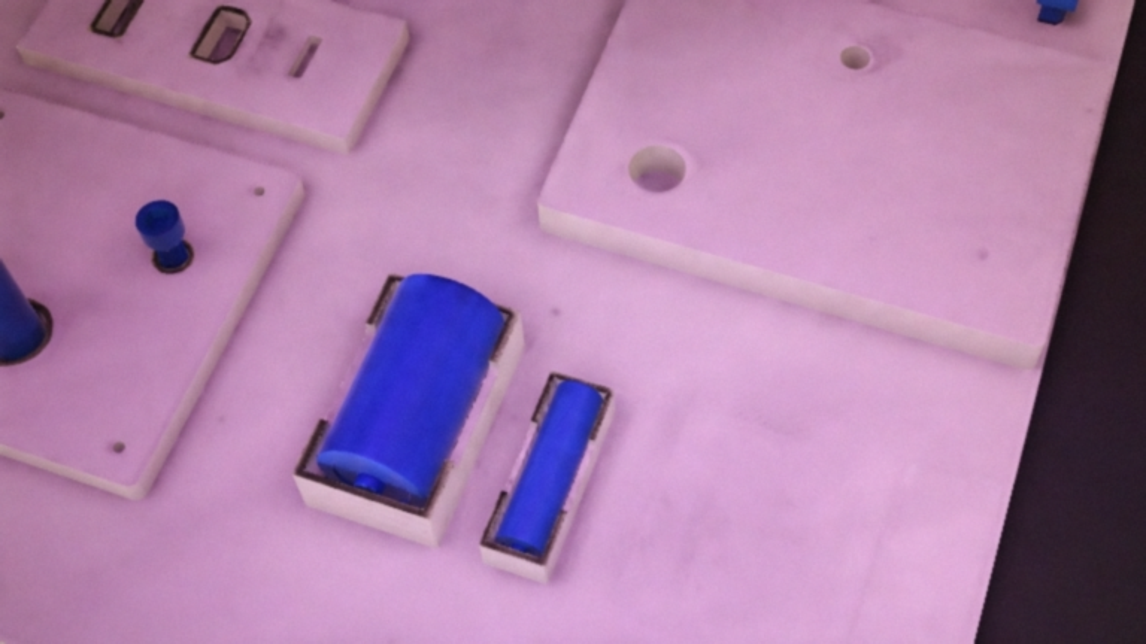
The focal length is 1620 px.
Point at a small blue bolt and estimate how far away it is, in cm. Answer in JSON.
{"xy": [163, 213], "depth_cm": 46.6}
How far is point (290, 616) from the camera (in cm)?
43.0
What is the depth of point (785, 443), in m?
0.450
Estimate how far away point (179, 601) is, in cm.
43.4
